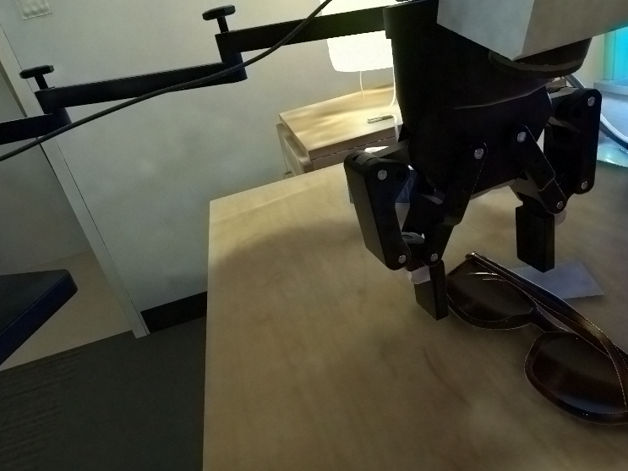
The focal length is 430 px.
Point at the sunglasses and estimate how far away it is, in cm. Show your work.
Location: (555, 360)
Edges: (536, 391), (589, 321)
Size in the image = √((589 − 536)² + (391 − 321)²) = 88 px
Real size ≈ 4.4 cm
Distance from the camera = focal length × real size / size in the image = 430 × 4.4 / 88 = 21.5 cm
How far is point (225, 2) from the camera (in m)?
1.25
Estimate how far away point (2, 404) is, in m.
1.41
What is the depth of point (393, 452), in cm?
19.8
